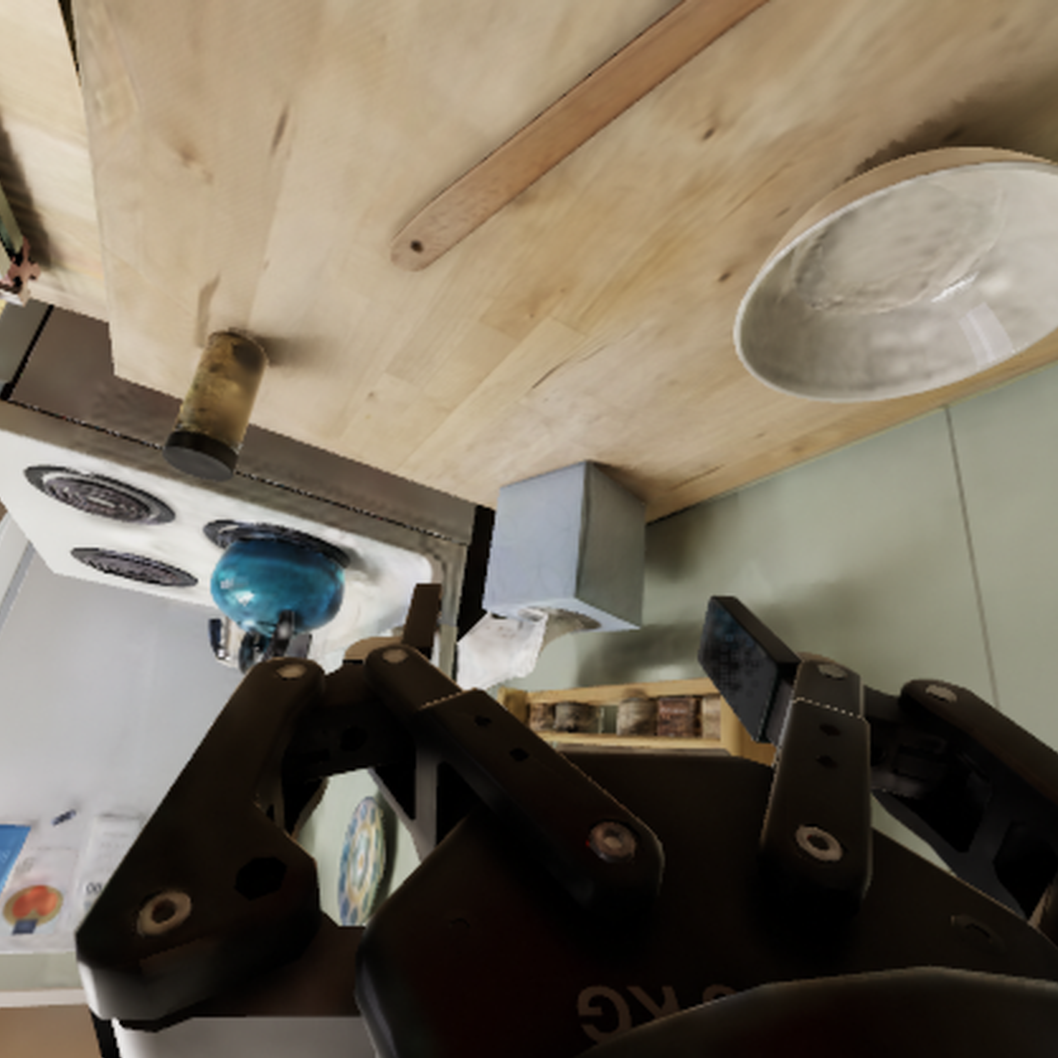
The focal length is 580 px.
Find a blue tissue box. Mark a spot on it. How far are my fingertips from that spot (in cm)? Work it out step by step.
Where the fingertips would meet: at (569, 608), depth ≈ 17.0 cm
Blue tissue box: at (569, 554), depth ≈ 50.8 cm
Ahead = object depth − fingertip depth = 50.8 − 17.0 = 33.8 cm
Right of the fingertips ≈ 4.6 cm
Down from the fingertips ≈ -1.2 cm
Distance = √(ahead² + right² + down²) = √(33.8² + 4.6² + (-1.2)²) = 34.1 cm
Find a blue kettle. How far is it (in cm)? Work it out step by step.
Pixel: (295, 572)
Opposite edges: (243, 540), (314, 631)
Span in pixels = √((314 − 243)² + (631 − 540)²) = 115 px
Real span ≈ 17.0 cm
Distance from the camera = focal length × real span ÷ span in pixels = 580 × 17.0 ÷ 115 = 85.7 cm
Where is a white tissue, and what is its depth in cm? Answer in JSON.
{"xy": [498, 660], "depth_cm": 57.2}
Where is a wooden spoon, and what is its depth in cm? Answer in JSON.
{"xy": [643, 69], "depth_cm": 23.3}
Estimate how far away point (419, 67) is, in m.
0.25
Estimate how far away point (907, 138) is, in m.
0.25
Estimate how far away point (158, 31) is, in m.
0.25
